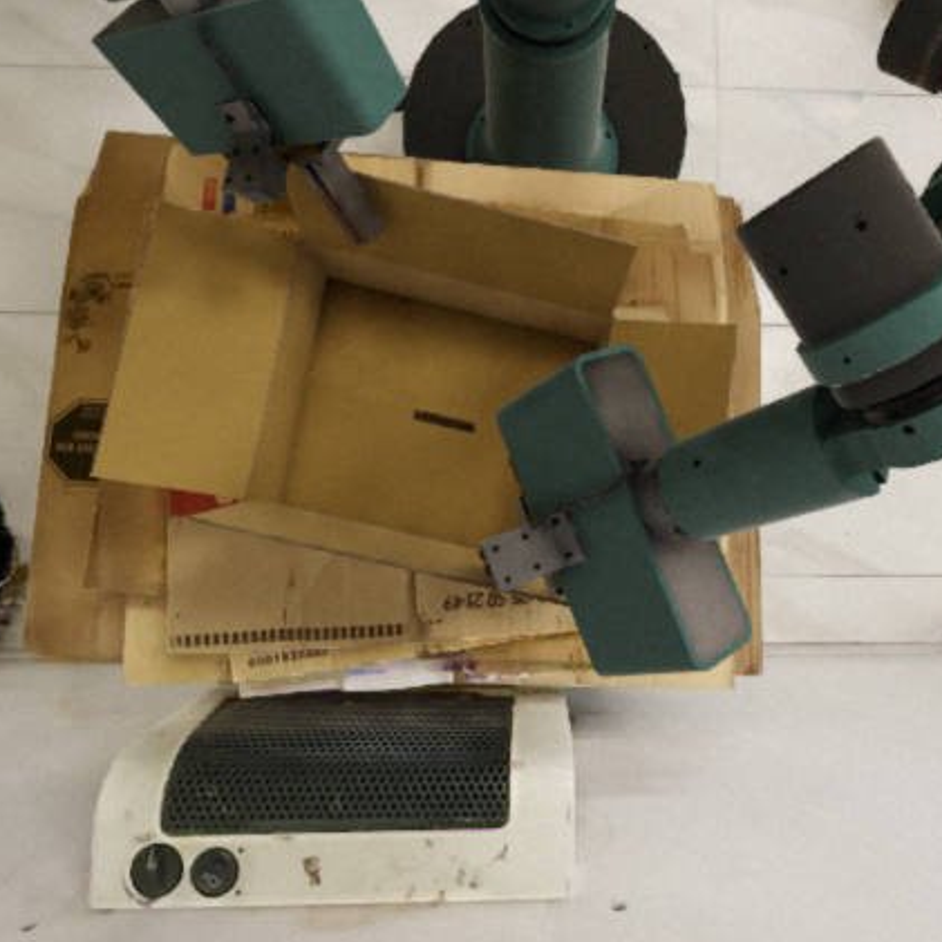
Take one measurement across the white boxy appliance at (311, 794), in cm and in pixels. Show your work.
Actual size ≈ 34.0 cm
Edge pixels: (98, 797), (575, 792)
Size in the image = √((575 - 98)² + (797 - 792)²) = 477 px
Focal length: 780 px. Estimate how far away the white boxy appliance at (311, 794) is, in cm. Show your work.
Distance = focal length · actual size / size in the image = 780 · 34.0 / 477 = 55.6 cm
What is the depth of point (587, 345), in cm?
64.5
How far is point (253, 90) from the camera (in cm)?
39.7
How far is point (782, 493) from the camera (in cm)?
29.5
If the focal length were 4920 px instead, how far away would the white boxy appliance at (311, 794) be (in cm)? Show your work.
Distance = focal length · actual size / size in the image = 4920 · 34.0 / 477 = 350.7 cm
